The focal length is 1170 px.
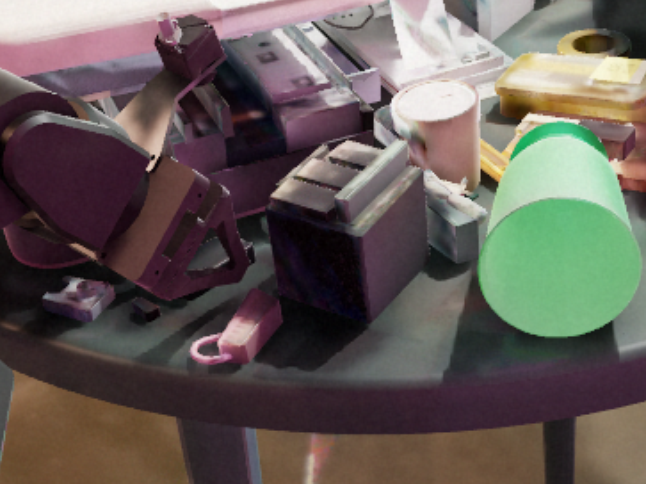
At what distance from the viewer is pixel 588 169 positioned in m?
0.626

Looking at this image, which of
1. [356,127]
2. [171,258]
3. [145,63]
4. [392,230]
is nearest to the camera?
[171,258]

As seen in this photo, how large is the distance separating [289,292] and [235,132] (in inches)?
5.25

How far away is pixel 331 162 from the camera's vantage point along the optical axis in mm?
676

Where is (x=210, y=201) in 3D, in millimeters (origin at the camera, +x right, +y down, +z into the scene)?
(-59, -21, 615)

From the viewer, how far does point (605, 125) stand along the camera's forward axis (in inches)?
30.12

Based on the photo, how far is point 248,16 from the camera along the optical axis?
2.263 feet

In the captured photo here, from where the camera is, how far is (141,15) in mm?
665

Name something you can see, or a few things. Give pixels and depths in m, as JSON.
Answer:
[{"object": "green cup", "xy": [575, 203], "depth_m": 0.706}, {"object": "pink block", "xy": [253, 333], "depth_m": 0.628}, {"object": "dark ridged block", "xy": [371, 205], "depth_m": 0.637}, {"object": "yellow case", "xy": [620, 79], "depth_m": 0.805}]

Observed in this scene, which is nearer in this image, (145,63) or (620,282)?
(620,282)

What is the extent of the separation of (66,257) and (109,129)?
0.181m

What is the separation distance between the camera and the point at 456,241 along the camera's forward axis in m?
0.683

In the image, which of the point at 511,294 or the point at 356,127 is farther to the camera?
the point at 356,127

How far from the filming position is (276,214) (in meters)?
0.641

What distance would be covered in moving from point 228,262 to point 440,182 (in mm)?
141

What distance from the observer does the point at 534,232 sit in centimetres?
70.0

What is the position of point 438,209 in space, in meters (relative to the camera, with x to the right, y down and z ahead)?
(0.068, -0.019, 0.692)

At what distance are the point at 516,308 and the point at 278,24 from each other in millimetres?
223
